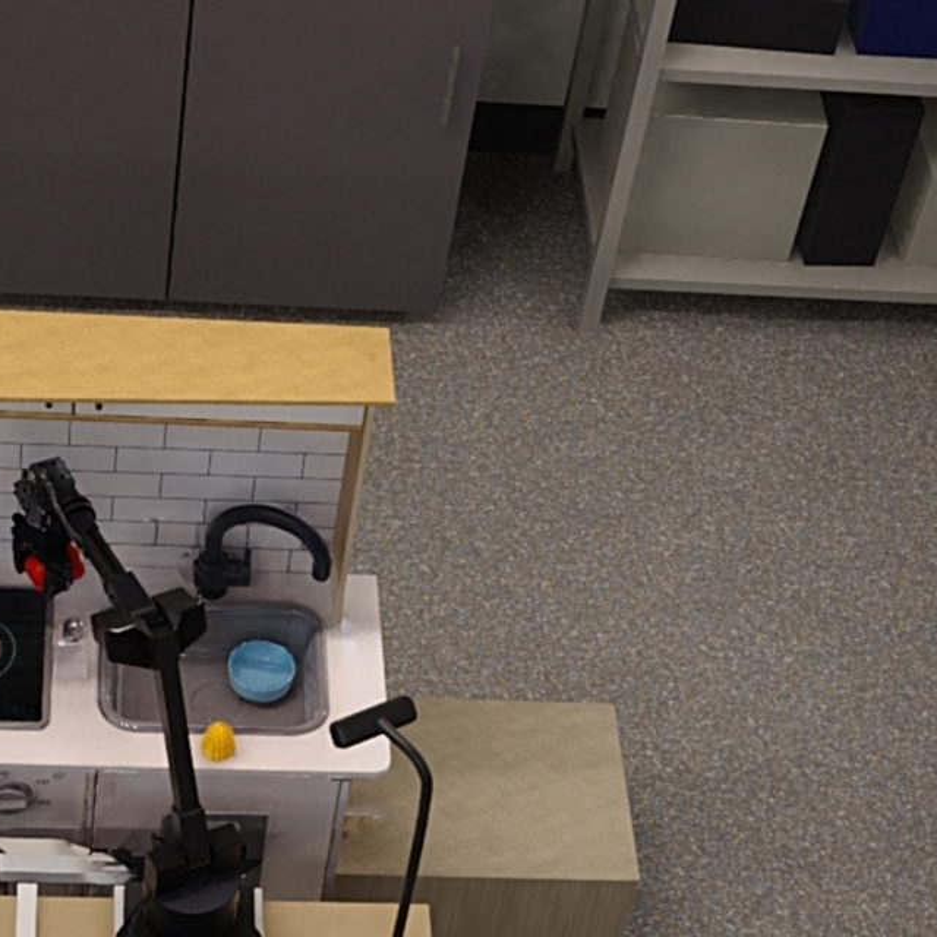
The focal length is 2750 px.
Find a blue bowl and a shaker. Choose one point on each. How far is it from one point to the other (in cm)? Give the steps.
Blue bowl: pixel (271, 680), depth ≈ 322.6 cm
Shaker: pixel (72, 641), depth ≈ 307.1 cm
Difference across the image ≈ 22.3 cm
Depth difference = 322.6 − 307.1 = 15.5 cm
Straight-line distance = √(difference across the image² + depth difference²) = √(22.3² + 15.5²) = 27.2 cm
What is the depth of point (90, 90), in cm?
401.2
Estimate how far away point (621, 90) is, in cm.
444.6
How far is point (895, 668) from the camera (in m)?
4.03
